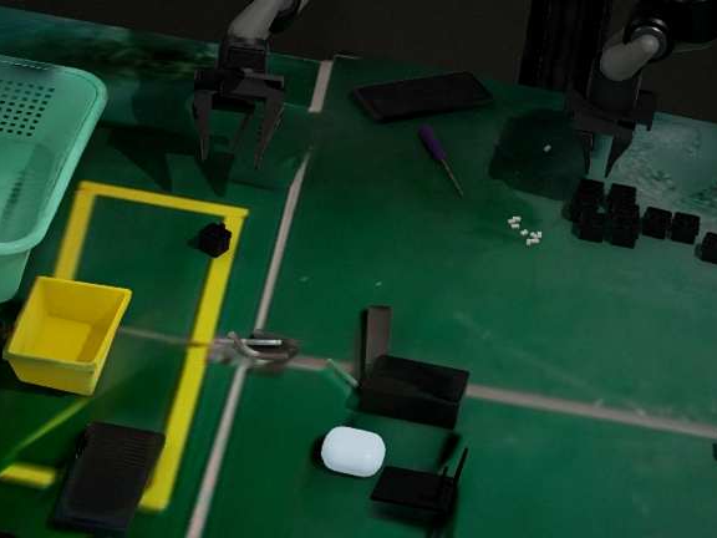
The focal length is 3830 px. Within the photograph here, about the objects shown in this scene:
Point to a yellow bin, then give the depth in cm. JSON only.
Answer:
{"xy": [74, 335], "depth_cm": 411.2}

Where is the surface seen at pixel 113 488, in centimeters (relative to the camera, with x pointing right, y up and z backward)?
(-24.9, -22.3, -389.3)

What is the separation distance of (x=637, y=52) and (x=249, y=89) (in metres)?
0.436

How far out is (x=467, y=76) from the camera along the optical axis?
15.111ft

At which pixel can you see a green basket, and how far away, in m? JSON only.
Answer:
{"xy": [0, 174], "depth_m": 4.339}

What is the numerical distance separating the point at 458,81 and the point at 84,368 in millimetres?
801

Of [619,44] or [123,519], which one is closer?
[123,519]

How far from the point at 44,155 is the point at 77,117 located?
6.5 cm

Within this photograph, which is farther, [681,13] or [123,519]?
[681,13]

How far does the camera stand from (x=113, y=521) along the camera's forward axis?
3.852 m

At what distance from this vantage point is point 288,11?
4325 millimetres

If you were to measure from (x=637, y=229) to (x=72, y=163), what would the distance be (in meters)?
0.655

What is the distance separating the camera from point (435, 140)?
448.2 centimetres

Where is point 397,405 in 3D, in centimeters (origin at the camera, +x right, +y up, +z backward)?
(4.1, -14.4, -405.1)

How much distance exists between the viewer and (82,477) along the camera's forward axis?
3.901 meters

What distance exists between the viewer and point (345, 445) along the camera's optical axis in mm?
3971

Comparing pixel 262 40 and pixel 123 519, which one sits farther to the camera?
pixel 262 40

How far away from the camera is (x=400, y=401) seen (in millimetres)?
4048

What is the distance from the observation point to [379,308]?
4.198 metres
